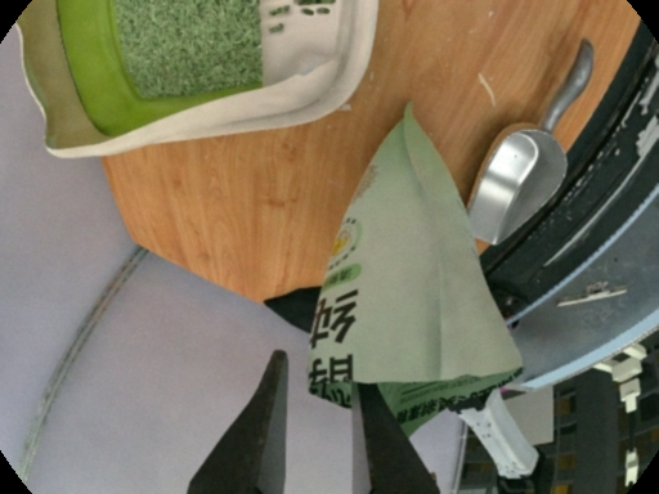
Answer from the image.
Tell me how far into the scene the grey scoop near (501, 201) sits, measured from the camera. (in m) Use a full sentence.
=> Seen from the camera, the grey scoop near (501, 201) lies at a depth of 0.243 m.
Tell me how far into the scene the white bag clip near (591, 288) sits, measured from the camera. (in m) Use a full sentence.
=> Seen from the camera, the white bag clip near (591, 288) lies at a depth of 0.277 m.
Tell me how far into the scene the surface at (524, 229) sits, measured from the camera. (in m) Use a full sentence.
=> Seen from the camera, the surface at (524, 229) lies at a depth of 0.275 m.
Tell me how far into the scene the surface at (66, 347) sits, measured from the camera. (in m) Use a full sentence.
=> Seen from the camera, the surface at (66, 347) lies at a depth of 0.391 m.
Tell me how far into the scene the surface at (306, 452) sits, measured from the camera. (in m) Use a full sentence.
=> Seen from the camera, the surface at (306, 452) lies at a depth of 0.459 m.
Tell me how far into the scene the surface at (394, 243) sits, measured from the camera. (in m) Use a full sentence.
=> Seen from the camera, the surface at (394, 243) lies at a depth of 0.126 m.
